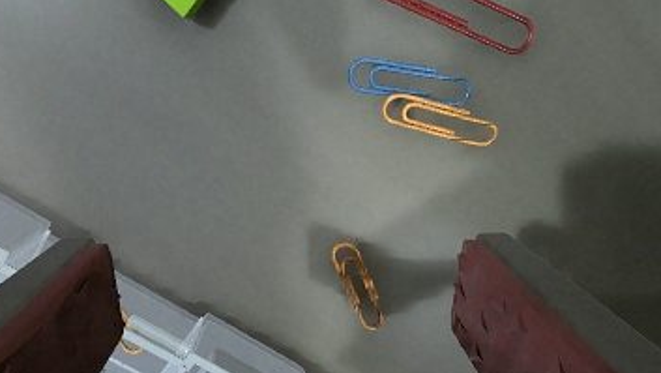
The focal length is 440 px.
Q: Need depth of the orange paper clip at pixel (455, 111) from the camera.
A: 0.121 m
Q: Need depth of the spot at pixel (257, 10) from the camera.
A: 0.116 m
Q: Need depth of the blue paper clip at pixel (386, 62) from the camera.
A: 0.119 m
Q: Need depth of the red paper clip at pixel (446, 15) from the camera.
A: 0.117 m
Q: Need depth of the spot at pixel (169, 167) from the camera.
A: 0.124 m
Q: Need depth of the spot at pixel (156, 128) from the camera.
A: 0.121 m
